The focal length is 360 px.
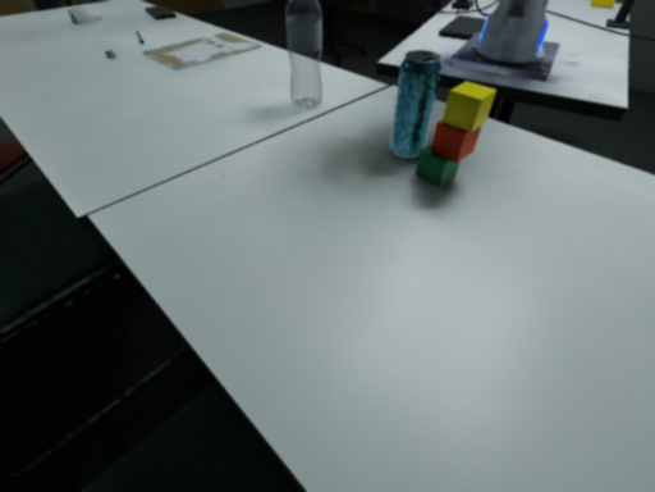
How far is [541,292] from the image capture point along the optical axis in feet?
1.466

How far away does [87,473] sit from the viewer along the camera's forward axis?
3.115 ft

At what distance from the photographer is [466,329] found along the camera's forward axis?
409 mm

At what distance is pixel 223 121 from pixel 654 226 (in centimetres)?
78.2

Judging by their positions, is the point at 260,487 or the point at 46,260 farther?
the point at 46,260

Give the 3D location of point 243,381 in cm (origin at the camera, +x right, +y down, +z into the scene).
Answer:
(-8.4, 13.5, 36.6)

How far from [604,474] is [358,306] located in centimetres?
26.2

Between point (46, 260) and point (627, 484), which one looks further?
point (46, 260)

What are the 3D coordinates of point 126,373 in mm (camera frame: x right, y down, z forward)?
(-634, 401, 1146)

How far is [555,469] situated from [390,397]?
146mm

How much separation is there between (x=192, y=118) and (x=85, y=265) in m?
0.417

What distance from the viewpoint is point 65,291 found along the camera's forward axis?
81.0cm

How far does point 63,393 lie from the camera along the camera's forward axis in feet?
3.606

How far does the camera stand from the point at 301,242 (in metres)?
0.510

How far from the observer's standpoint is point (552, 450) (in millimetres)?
321

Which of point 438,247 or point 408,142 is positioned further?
point 408,142

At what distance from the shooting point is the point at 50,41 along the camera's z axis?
1188 millimetres
